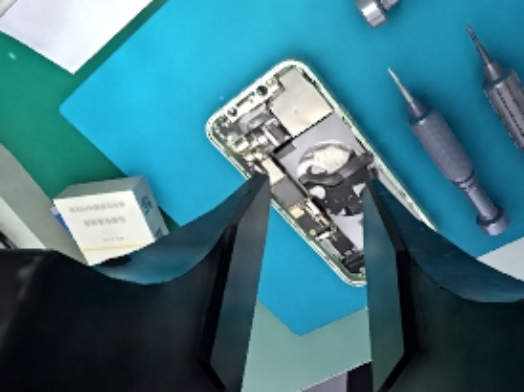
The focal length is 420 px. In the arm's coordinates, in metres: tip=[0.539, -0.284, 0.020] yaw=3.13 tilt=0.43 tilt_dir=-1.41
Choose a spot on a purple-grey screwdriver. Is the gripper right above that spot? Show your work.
Purple-grey screwdriver: at (456, 163)
Where the gripper would land: (334, 83)
Error right in the image ≈ 0.066 m
Error up in the image ≈ -0.032 m
Image right, in the arm's axes = (cos(yaw), sin(yaw)) = (cos(3.13), sin(3.13)) = (-1.000, 0.012)
Image up, in the arm's axes = (-sin(yaw), cos(yaw)) = (-0.012, -1.000)
Move = error right × image right + error up × image up = 0.066 × (-1.000, 0.012) + (-0.032) × (-0.012, -1.000) = (-0.066, 0.033) m
Target = tip + move = (0.539, -0.284) + (-0.066, 0.033) = (0.473, -0.251) m
Distance to move = √((-0.066)² + 0.033²) = 0.074 m
Lined up (within 0.02 m)? 0.074 ≥ 0.02, so no
